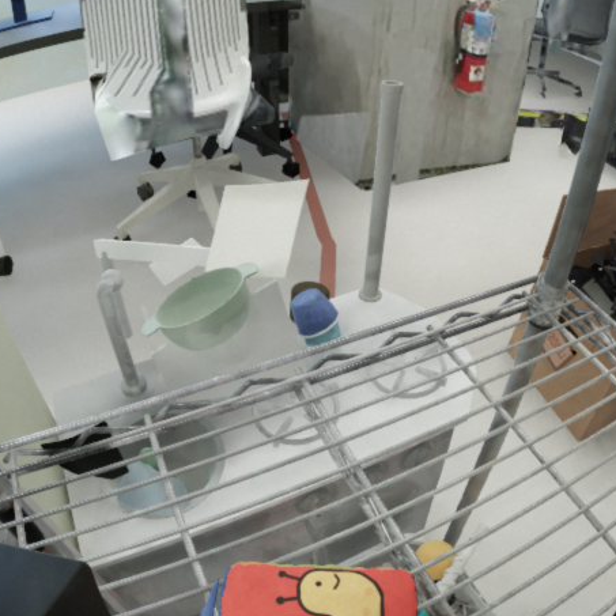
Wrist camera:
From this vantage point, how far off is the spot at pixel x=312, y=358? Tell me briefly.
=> Close to 77.4 centimetres.
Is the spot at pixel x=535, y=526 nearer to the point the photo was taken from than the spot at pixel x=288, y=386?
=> Nope
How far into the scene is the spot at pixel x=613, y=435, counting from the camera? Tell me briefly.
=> 117.8 centimetres from the camera.
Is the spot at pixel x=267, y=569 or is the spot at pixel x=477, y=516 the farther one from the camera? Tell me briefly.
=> The farther one is the spot at pixel x=477, y=516.
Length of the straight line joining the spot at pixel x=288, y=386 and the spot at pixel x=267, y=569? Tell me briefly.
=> ~21.5 centimetres
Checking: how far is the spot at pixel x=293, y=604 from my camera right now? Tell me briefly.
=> 18.8 centimetres.
